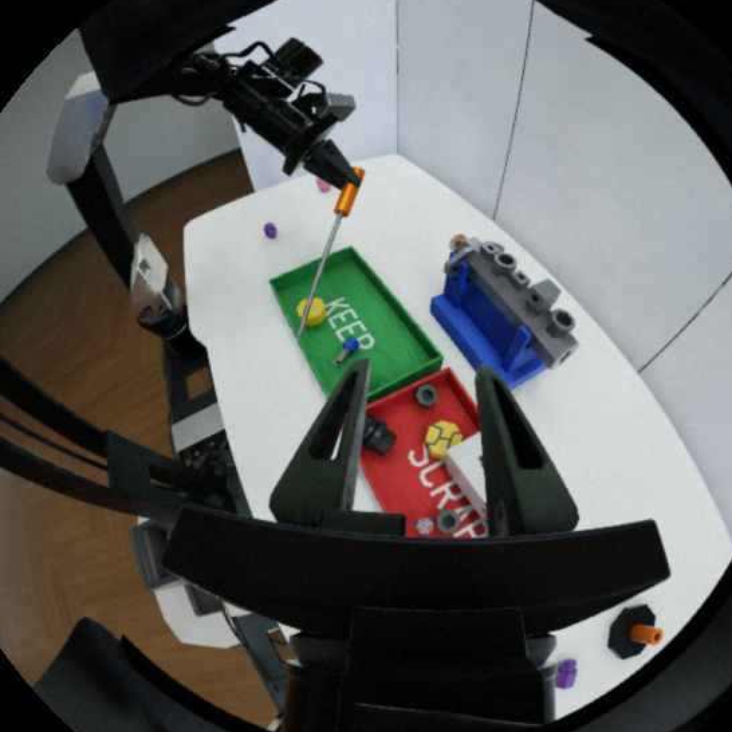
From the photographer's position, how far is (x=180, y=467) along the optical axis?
1.131ft

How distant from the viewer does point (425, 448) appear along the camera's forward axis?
1.154 ft

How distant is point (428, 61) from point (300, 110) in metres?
0.41

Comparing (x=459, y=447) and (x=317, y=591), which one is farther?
(x=459, y=447)

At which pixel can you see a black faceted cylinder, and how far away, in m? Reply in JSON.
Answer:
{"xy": [382, 435], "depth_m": 0.332}

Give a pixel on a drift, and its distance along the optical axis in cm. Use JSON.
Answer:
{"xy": [347, 193], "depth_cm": 36.0}

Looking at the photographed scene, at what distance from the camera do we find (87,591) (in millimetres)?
818

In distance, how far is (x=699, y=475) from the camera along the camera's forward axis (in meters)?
0.28

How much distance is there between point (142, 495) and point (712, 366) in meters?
0.68

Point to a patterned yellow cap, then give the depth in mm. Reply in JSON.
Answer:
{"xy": [439, 444], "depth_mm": 328}

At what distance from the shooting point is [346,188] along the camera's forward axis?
36.1cm

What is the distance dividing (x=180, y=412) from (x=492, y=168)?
2.420ft

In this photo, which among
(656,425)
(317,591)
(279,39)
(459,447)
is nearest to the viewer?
(317,591)

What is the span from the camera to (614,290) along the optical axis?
37.7cm

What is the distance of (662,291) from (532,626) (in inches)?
18.59

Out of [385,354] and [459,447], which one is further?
[385,354]

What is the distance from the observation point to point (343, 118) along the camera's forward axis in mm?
364

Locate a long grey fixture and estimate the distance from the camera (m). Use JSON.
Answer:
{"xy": [494, 268], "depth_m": 0.329}

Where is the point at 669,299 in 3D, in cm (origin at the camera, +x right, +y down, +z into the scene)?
(40.0, -9.5, 28.8)

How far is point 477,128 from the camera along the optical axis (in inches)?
18.56

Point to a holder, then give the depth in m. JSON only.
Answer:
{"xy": [634, 622], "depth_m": 0.195}

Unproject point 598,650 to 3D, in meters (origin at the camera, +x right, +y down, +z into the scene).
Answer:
(0.267, 0.332, 0.198)
